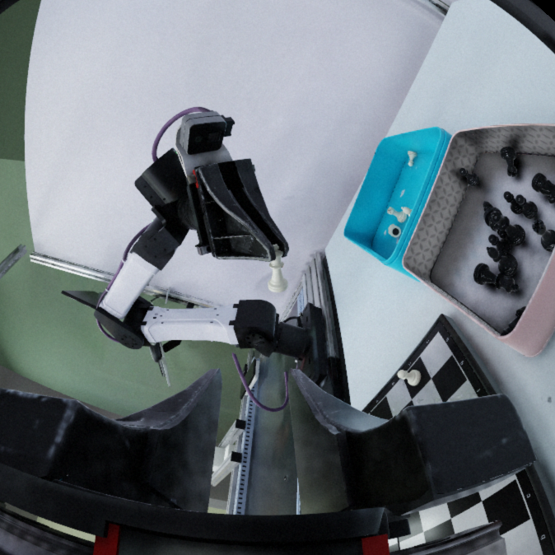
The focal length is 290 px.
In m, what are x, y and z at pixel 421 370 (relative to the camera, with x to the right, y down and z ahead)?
(0.145, 0.087, 0.258)

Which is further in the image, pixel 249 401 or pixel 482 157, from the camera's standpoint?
pixel 249 401

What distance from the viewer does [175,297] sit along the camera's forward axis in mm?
894

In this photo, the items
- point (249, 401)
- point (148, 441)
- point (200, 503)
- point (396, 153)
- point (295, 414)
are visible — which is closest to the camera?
point (148, 441)

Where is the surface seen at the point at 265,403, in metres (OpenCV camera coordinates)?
(-0.032, 0.363, 0.786)

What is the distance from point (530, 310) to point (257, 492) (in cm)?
70.0

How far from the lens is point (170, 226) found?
383mm

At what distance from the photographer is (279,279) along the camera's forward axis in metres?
0.277

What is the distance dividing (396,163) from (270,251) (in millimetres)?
334

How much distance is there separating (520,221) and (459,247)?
0.265 ft

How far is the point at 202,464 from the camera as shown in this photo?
89 mm

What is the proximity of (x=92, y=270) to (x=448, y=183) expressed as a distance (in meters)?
0.981

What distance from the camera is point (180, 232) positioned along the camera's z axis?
15.63 inches

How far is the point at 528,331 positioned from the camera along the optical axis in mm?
142

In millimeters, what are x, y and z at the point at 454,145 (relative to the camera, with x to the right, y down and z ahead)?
(197, -154, 265)

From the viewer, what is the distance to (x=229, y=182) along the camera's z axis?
0.998 ft

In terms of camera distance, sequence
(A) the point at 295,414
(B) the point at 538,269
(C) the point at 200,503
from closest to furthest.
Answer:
(C) the point at 200,503 < (A) the point at 295,414 < (B) the point at 538,269

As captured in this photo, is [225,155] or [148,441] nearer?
[148,441]

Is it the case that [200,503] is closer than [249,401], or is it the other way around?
[200,503]

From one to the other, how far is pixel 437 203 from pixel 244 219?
0.689 feet

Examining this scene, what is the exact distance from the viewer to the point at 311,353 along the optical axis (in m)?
0.516

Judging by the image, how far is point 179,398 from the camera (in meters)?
0.088

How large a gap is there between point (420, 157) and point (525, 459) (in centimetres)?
47.7
